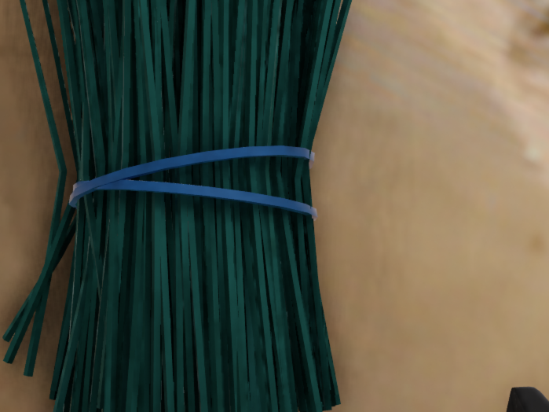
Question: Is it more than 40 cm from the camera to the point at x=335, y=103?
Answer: Nope

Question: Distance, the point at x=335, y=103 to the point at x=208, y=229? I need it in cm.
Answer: ~6.0 cm

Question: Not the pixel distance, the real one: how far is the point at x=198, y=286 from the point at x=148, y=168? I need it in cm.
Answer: ~1.8 cm

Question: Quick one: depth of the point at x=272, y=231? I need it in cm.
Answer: ~13.4 cm

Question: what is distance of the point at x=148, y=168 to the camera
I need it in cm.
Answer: ~13.1 cm

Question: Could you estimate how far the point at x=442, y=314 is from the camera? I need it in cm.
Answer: ~18.0 cm

